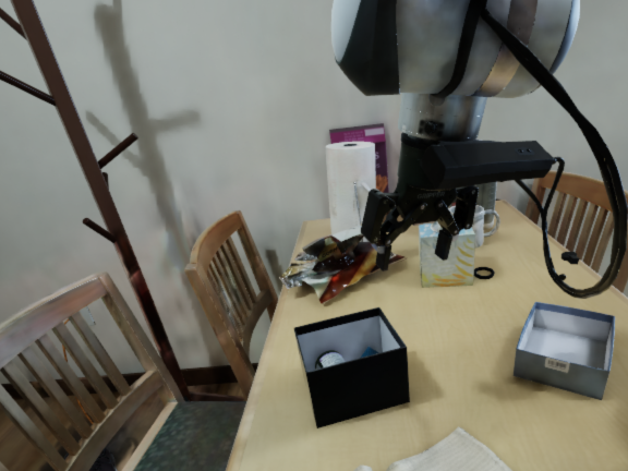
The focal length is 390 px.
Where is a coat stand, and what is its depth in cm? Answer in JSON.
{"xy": [51, 73], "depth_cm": 100.2}
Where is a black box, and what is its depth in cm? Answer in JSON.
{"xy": [346, 397], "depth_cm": 58.3}
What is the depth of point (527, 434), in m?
0.544
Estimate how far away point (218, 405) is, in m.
1.092
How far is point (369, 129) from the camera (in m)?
1.344
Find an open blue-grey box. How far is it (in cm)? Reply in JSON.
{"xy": [575, 366], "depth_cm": 57.7}
